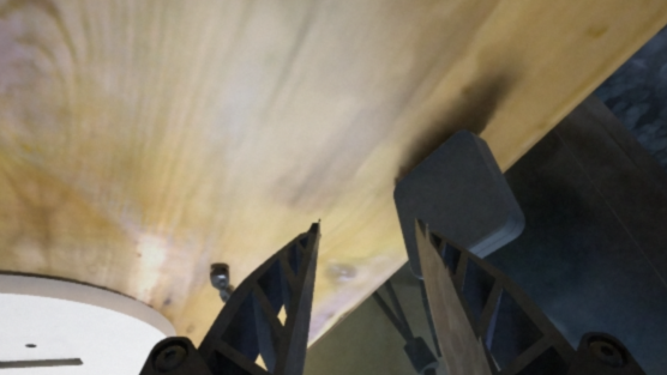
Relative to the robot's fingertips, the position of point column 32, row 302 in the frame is lower.
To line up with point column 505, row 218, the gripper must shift right.
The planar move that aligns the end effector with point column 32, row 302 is 20.3 cm left and 12.0 cm down.
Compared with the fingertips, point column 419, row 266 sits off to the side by 2.7 cm right.
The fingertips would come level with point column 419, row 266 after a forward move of 3.2 cm.
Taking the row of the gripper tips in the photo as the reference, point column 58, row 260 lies below it.
